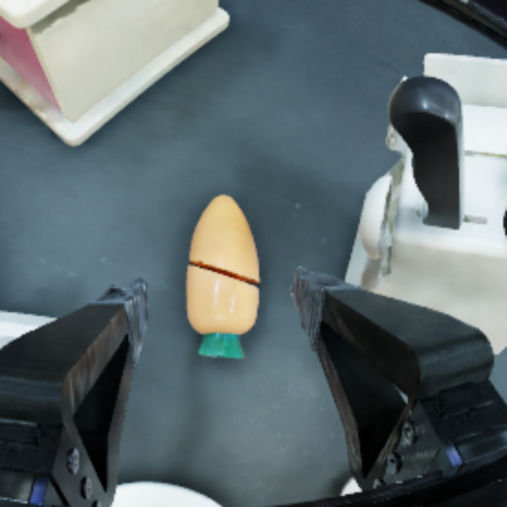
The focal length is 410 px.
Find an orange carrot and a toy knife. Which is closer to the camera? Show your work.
Orange carrot: pixel (223, 292), depth ≈ 17.7 cm
Toy knife: pixel (425, 120), depth ≈ 7.7 cm
Compare the depths: 7.7 < 17.7
Closer to the camera: toy knife
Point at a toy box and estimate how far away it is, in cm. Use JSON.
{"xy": [89, 2], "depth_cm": 17.4}
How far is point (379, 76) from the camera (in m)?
0.274
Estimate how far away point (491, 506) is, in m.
0.032
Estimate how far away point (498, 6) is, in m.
0.293
